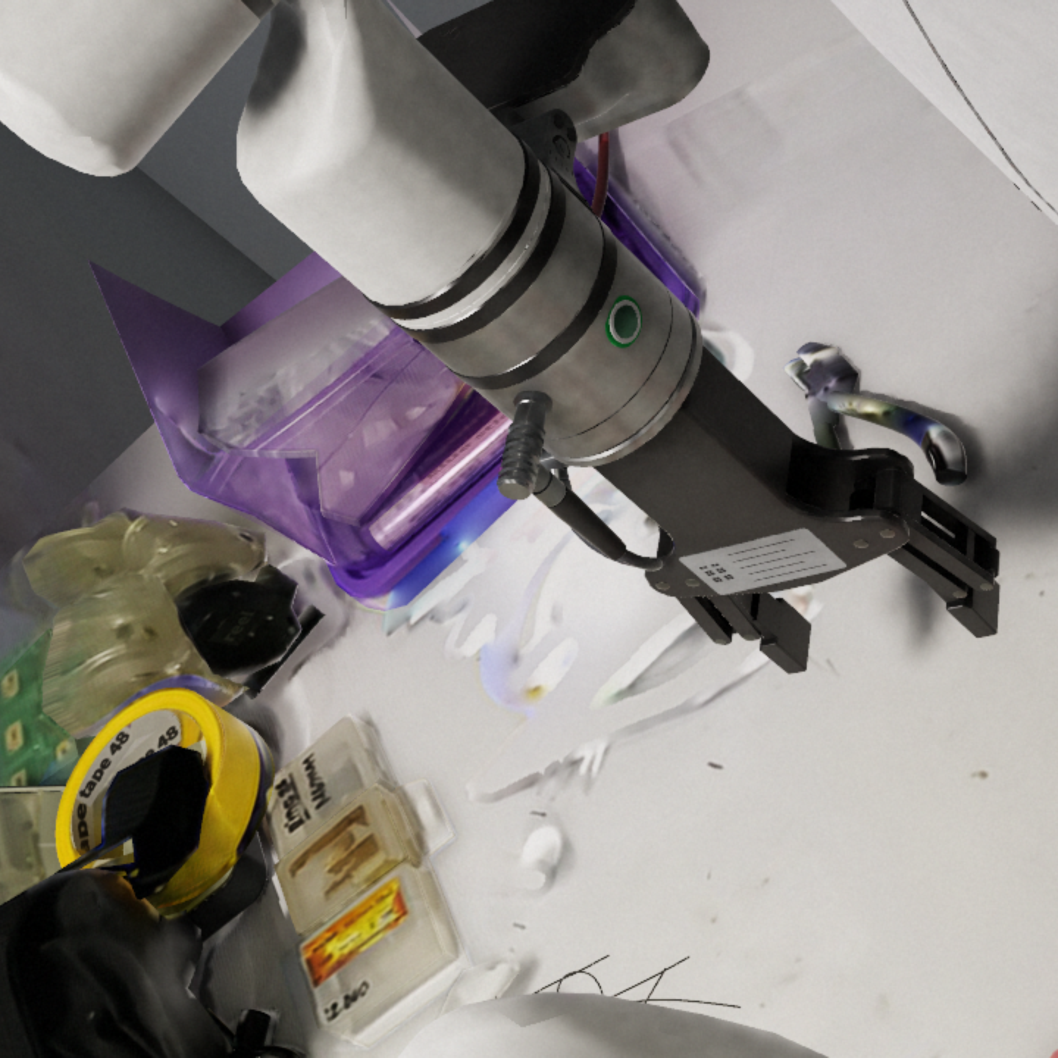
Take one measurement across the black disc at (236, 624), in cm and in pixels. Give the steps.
True span ≈ 5.2 cm
Endpoints: (206, 661), (281, 572)
Span in pixels = √((281 - 206)² + (661 - 572)²) = 116 px
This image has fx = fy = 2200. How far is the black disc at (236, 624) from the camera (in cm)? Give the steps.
Depth = focal length × true span / span in pixels = 2200 × 5.2 / 116 = 98.6 cm
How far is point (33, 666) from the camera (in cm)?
110.1
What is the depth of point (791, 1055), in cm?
25.7
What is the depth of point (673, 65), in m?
0.621
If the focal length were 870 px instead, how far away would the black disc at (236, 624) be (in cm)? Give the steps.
Depth = focal length × true span / span in pixels = 870 × 5.2 / 116 = 39.0 cm
